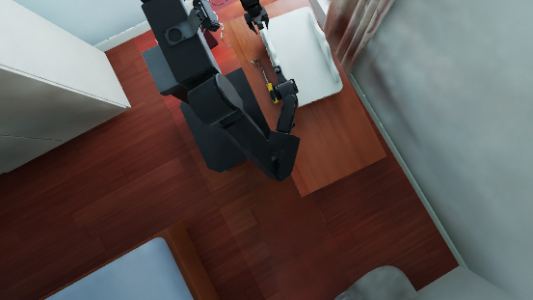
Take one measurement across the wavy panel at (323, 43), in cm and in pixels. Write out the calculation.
Actual size ≈ 37.8 cm
Edge pixels: (310, 11), (339, 80)
Apparent size = √((339 - 310)² + (80 - 11)²) = 75 px
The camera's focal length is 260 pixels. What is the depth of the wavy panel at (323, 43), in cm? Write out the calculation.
Distance from the camera = focal length × actual size / apparent size = 260 × 37.8 / 75 = 131.0 cm
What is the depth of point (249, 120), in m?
0.834
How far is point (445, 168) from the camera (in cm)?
142.9
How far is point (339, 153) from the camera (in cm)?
133.3
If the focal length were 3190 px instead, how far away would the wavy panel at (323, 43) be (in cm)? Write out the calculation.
Distance from the camera = focal length × actual size / apparent size = 3190 × 37.8 / 75 = 1607.8 cm
